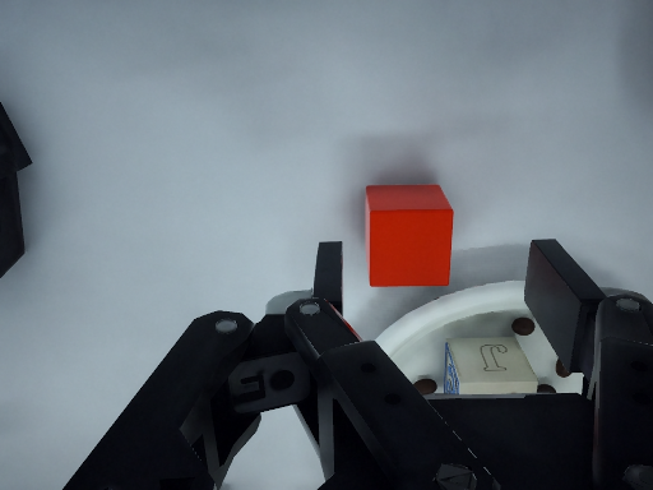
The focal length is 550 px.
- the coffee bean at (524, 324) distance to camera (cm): 23.0
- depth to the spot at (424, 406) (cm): 8.7
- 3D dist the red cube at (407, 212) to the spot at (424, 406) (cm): 10.7
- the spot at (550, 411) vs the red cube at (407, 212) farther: red cube at (407, 212)
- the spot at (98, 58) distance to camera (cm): 19.9
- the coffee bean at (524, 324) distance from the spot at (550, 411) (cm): 14.2
